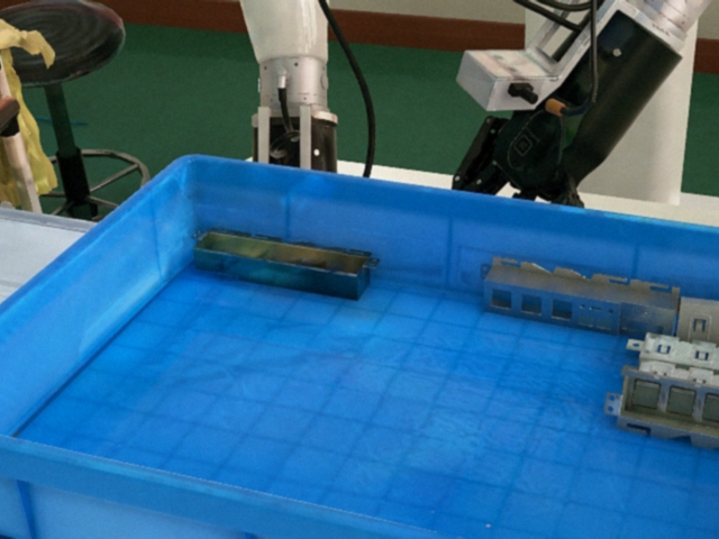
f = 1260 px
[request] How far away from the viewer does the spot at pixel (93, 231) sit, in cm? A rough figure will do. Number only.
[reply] 80
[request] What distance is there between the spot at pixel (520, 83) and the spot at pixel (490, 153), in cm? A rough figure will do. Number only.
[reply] 14
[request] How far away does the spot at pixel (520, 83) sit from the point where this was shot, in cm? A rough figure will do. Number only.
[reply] 88
